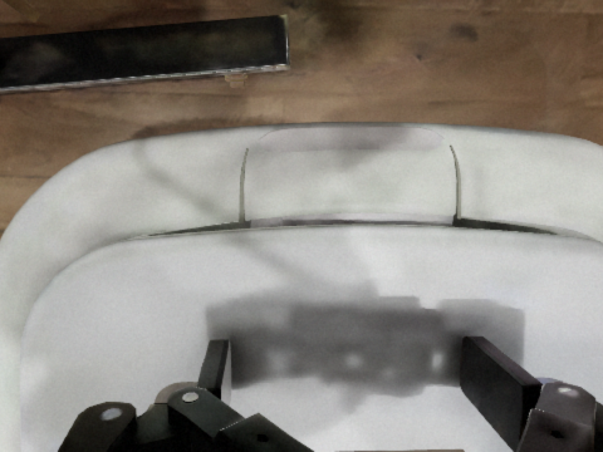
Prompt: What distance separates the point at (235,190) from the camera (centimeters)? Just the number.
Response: 16.2

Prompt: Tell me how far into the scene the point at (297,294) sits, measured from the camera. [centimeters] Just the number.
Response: 15.5

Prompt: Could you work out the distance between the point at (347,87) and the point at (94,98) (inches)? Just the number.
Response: 17.3

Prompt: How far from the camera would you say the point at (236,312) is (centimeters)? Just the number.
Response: 15.3

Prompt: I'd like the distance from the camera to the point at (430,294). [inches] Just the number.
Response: 6.2

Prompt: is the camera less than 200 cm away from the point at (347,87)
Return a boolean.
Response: True

